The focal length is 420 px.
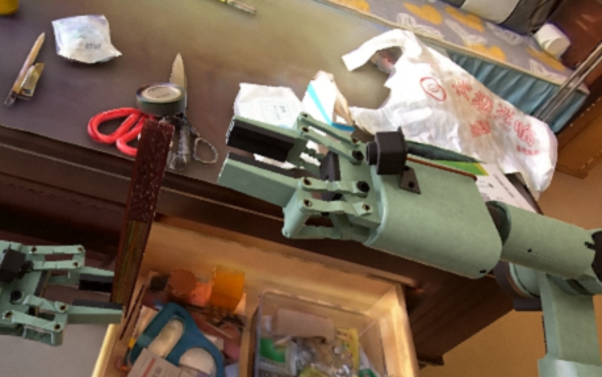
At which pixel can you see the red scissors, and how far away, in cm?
(92, 130), 47.7 cm

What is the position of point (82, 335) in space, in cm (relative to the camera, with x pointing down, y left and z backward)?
(29.4, 43.8, -81.1)

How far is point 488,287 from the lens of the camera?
2.336ft

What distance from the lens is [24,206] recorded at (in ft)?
1.84

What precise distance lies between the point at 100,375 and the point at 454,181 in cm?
44.9

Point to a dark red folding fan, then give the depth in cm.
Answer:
(157, 160), 30.3 cm

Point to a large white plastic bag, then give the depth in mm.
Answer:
(450,104), 754 mm

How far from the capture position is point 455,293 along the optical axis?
72.6cm

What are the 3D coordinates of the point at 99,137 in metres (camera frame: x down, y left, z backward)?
(-0.061, 0.240, -0.476)

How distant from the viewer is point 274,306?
0.73 m

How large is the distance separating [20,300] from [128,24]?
490mm

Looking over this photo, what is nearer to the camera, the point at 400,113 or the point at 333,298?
the point at 400,113

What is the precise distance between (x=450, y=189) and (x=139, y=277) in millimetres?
568

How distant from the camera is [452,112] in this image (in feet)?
2.47

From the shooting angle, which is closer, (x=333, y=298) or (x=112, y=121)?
(x=112, y=121)

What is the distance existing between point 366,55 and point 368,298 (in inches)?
19.03

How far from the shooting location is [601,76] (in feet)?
5.91

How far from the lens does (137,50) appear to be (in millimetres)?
640

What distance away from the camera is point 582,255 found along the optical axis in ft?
1.21

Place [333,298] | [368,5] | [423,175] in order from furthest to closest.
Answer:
[368,5] → [333,298] → [423,175]
